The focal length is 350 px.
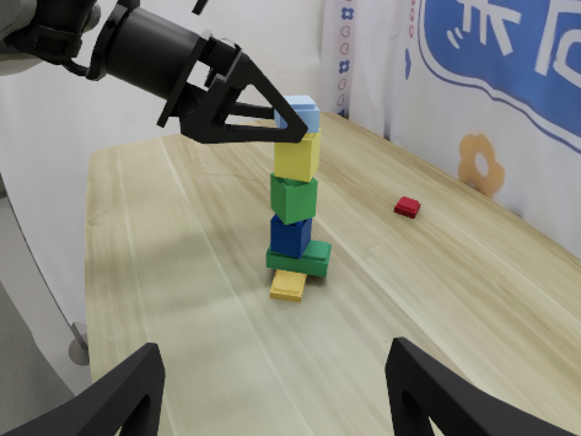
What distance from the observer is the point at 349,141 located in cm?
70.3

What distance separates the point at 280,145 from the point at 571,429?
1.209 ft

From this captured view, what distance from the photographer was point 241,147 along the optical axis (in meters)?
0.66

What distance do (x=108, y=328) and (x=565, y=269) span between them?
0.56 m

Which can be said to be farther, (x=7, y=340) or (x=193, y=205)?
(x=193, y=205)

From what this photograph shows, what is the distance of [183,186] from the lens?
1.756ft

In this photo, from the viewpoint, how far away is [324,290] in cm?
36.0

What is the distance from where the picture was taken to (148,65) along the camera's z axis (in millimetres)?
210

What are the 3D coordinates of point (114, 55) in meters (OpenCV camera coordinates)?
(-0.120, -0.110, 0.201)

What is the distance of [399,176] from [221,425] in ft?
1.57

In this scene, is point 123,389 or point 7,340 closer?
point 123,389

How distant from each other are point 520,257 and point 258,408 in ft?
1.23

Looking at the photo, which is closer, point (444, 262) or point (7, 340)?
point (7, 340)

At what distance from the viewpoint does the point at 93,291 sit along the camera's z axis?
33.7 centimetres

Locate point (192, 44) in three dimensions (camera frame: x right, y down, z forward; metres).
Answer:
(-0.068, -0.120, 0.217)

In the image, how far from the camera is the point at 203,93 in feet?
0.84

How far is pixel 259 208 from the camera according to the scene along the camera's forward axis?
48.8 centimetres
